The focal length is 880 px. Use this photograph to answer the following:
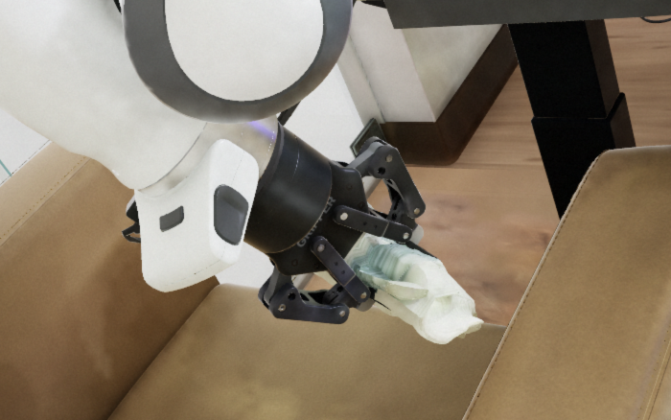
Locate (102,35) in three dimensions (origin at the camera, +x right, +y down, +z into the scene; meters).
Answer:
(-0.116, -0.087, 0.438)

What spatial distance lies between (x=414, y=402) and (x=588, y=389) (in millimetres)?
373

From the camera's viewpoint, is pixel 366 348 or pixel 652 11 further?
pixel 366 348

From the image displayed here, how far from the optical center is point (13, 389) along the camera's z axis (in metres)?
0.92

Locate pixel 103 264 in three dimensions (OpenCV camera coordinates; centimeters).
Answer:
(-26.3, 6.1, 99.7)

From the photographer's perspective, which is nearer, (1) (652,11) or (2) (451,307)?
(2) (451,307)

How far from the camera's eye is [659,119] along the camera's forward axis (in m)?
1.79

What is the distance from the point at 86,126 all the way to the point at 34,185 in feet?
1.80

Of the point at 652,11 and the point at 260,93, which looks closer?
the point at 260,93

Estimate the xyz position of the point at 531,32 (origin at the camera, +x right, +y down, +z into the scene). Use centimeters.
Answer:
(17.0, -15.4, 76.0)

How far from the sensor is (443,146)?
1.92 m

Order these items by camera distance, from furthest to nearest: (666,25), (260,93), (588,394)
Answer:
1. (666,25)
2. (588,394)
3. (260,93)

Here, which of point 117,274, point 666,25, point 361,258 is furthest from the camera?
point 666,25

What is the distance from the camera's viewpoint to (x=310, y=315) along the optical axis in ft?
1.94

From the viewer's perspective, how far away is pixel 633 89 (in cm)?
190.2

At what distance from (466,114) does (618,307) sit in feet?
4.87

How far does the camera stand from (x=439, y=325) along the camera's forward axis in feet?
1.87

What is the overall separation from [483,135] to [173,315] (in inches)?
42.44

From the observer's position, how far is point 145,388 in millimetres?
1017

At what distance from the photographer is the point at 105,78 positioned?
1.448 ft

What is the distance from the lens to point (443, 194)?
1.87 m

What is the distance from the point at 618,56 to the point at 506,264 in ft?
2.25

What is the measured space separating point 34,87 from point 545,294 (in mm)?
329
